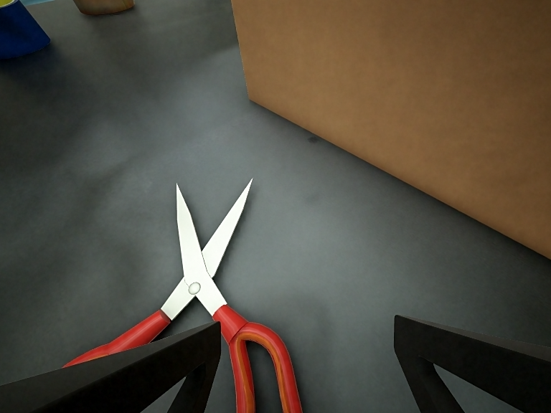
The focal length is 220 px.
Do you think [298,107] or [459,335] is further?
[298,107]

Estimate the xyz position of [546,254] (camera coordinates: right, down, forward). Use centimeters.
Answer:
(17.5, 3.0, 12.1)

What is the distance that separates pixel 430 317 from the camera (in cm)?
11.3

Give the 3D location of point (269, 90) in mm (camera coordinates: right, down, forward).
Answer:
(-2, -115, 215)

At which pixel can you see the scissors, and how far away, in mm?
(194, 257), 139 mm

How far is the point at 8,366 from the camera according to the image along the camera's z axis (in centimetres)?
12.4

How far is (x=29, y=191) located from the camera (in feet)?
0.64

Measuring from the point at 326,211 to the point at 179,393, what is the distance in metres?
0.12

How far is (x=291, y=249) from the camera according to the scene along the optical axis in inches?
5.67

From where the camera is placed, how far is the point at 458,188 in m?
0.14

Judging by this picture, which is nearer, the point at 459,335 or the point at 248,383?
the point at 459,335

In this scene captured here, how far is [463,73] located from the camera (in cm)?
10.0

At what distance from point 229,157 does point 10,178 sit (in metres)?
0.18

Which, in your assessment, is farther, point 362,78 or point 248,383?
point 362,78

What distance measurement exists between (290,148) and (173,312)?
153 mm

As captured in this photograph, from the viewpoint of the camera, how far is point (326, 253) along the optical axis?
5.51 inches

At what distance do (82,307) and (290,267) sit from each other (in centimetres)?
12.3

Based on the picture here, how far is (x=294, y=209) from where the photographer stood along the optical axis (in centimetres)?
16.2
